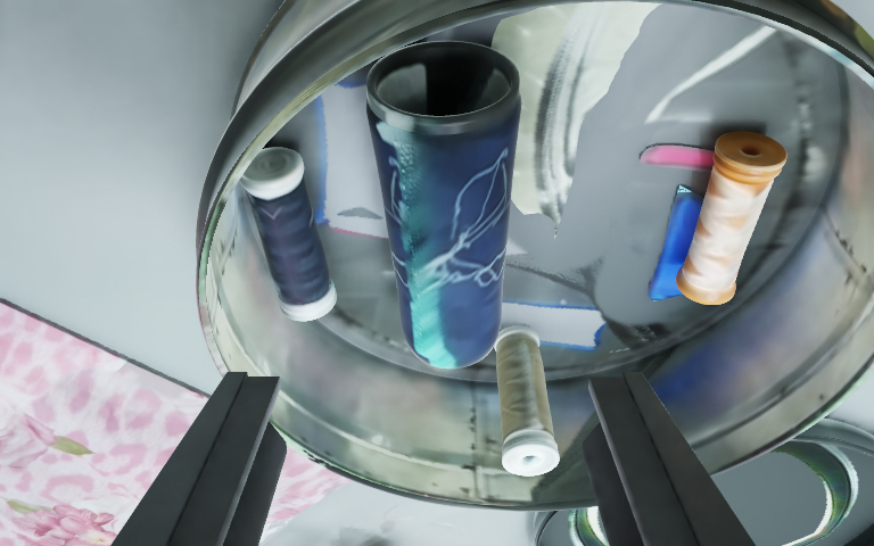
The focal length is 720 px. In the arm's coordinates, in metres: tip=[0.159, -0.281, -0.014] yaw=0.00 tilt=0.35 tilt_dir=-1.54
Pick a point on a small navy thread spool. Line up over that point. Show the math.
Small navy thread spool: pixel (268, 191)
Spot straight below the gripper: (433, 273)
Gap right in the image ≈ -0.048 m
Gap up in the image ≈ 0.018 m
Image right, in the arm's axes = (cos(yaw), sin(yaw)) = (cos(0.00), sin(0.00)) = (1.000, 0.000)
Image up, in the arm's axes = (-sin(yaw), cos(yaw)) = (0.000, 1.000)
Move = gap right · image right + gap up · image up = -0.048 · (1.000, 0.000) + 0.018 · (0.000, 1.000) = (-0.048, 0.018) m
Goal = tip + move = (0.159, -0.281) + (-0.048, 0.018) = (0.111, -0.263) m
Length of the move = √((-0.048)² + 0.018²) = 0.051 m
Lined up before the move (within 0.02 m)? 0.051 ≥ 0.02, so no
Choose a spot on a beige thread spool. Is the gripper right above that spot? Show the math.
Beige thread spool: pixel (535, 421)
Spot straight below the gripper: (433, 273)
Gap right in the image ≈ 0.034 m
Gap up in the image ≈ -0.061 m
Image right, in the arm's axes = (cos(yaw), sin(yaw)) = (cos(0.00), sin(0.00)) = (1.000, 0.000)
Image up, in the arm's axes = (-sin(yaw), cos(yaw)) = (0.000, 1.000)
Move = gap right · image right + gap up · image up = 0.034 · (1.000, 0.000) + (-0.061) · (0.000, 1.000) = (0.034, -0.061) m
Goal = tip + move = (0.159, -0.281) + (0.034, -0.061) = (0.193, -0.342) m
Length of the move = √(0.034² + (-0.061)²) = 0.070 m
Lined up (within 0.02 m)? 0.070 ≥ 0.02, so no
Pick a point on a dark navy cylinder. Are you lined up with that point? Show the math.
Dark navy cylinder: pixel (429, 133)
Spot straight below the gripper: (433, 273)
Gap right in the image ≈ -0.001 m
Gap up in the image ≈ 0.050 m
Image right, in the arm's axes = (cos(yaw), sin(yaw)) = (cos(0.00), sin(0.00)) = (1.000, 0.000)
Image up, in the arm's axes = (-sin(yaw), cos(yaw)) = (0.000, 1.000)
Move = gap right · image right + gap up · image up = -0.001 · (1.000, 0.000) + 0.050 · (0.000, 1.000) = (-0.001, 0.050) m
Goal = tip + move = (0.159, -0.281) + (-0.001, 0.050) = (0.158, -0.231) m
Length of the move = √((-0.001)² + 0.050²) = 0.050 m
Lined up (within 0.02 m)? 0.050 ≥ 0.02, so no
